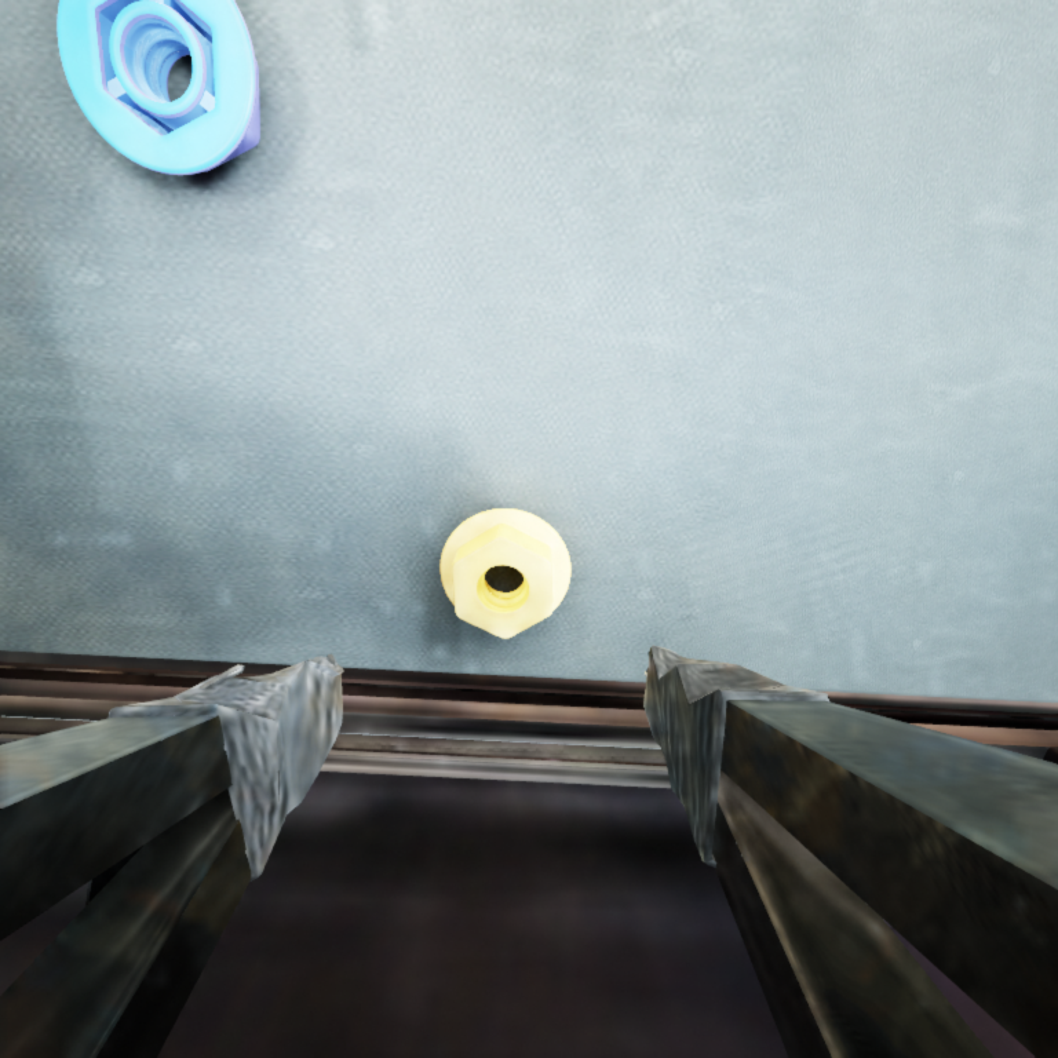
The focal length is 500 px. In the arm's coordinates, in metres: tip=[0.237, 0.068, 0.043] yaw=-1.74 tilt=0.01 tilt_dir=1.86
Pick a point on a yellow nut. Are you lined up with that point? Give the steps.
Yellow nut: at (526, 540)
Where the gripper would land: (510, 567)
Gap right in the picture: about 0.005 m
Gap up in the picture: about 0.011 m
Picture right, in the arm's axes = (cos(yaw), sin(yaw)) = (cos(-1.74), sin(-1.74)) = (-0.168, -0.986)
Picture up, in the arm's axes = (-sin(yaw), cos(yaw)) = (0.986, -0.168)
Move = gap right * picture right + gap up * picture up = 0.005 * (-0.168, -0.986) + 0.011 * (0.986, -0.168) = (0.010, -0.007) m
Goal = tip + move = (0.237, 0.068) + (0.010, -0.007) = (0.247, 0.061) m
Length of the move = sqrt(0.010^2 + (-0.007)^2) = 0.012 m
Lined up (within 0.02 m)? 0.012 < 0.02, so yes
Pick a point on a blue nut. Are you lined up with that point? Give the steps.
Blue nut: at (127, 102)
Where the gripper would land: (510, 567)
Gap right in the picture: about -0.070 m
Gap up in the picture: about 0.099 m
Picture right, in the arm's axes = (cos(yaw), sin(yaw)) = (cos(-1.74), sin(-1.74)) = (-0.168, -0.986)
Picture up, in the arm's axes = (-sin(yaw), cos(yaw)) = (0.986, -0.168)
Move = gap right * picture right + gap up * picture up = -0.070 * (-0.168, -0.986) + 0.099 * (0.986, -0.168) = (0.109, 0.052) m
Goal = tip + move = (0.237, 0.068) + (0.109, 0.052) = (0.346, 0.120) m
Length of the move = sqrt(0.109^2 + 0.052^2) = 0.121 m
Lined up (within 0.02 m)? 0.121 >= 0.02, so no
